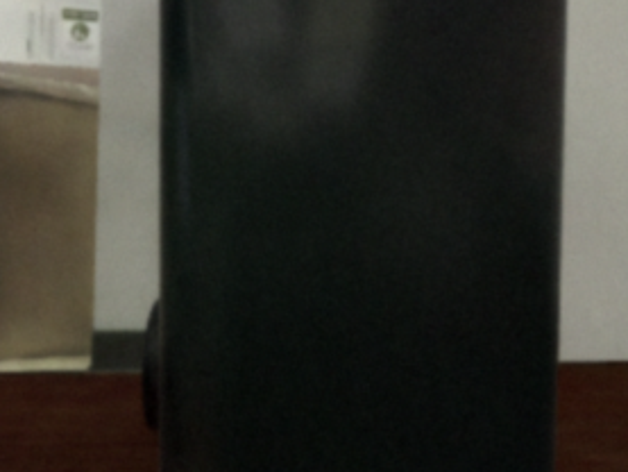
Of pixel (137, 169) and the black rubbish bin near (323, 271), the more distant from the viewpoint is pixel (137, 169).
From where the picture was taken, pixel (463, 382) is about 0.41 metres away.
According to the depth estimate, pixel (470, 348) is 0.41 metres from the camera.
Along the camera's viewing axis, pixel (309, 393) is 0.39 metres out.
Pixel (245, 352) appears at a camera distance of 0.38 metres.
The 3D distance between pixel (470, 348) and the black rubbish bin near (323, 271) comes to 0.14 metres.
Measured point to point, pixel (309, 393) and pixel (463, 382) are 0.13 metres apart.
